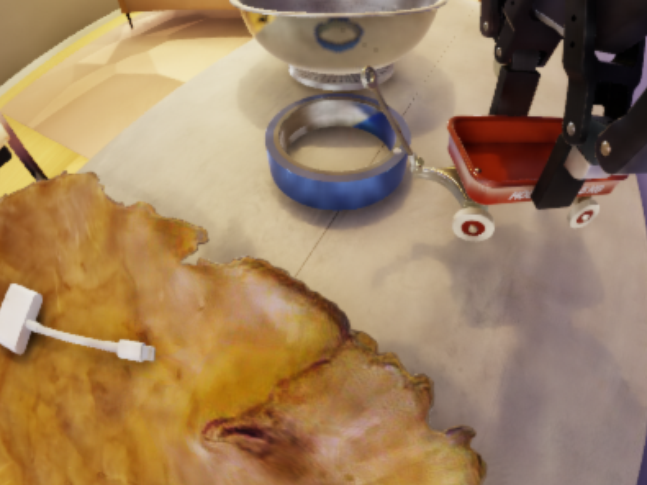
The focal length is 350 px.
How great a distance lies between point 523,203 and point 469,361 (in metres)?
0.117

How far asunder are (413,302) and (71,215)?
20.1cm

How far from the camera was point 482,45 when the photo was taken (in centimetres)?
35.4

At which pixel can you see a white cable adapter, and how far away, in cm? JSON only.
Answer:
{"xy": [22, 308], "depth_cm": 14.0}

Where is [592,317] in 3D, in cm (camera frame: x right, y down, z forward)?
(15.4, 4.6, 15.4)

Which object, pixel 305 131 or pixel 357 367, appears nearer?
pixel 357 367

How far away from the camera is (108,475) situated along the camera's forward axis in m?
0.112

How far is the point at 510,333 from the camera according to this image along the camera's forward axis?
6.13 inches

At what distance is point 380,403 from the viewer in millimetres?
97

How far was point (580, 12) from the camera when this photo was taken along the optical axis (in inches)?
2.67

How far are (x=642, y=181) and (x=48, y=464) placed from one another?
476 mm

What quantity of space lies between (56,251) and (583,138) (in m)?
0.266

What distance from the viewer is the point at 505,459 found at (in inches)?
4.75

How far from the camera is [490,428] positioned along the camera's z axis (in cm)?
13.0

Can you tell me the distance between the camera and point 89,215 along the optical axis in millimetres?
163

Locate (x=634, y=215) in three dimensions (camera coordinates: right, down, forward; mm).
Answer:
(244, -16, 193)

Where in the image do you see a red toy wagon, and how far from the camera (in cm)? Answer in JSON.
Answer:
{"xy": [506, 143], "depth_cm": 16.4}

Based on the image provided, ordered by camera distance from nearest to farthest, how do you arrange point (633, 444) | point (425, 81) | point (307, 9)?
1. point (633, 444)
2. point (425, 81)
3. point (307, 9)

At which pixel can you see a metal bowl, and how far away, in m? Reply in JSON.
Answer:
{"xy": [315, 38], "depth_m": 0.218}

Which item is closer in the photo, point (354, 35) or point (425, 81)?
point (354, 35)
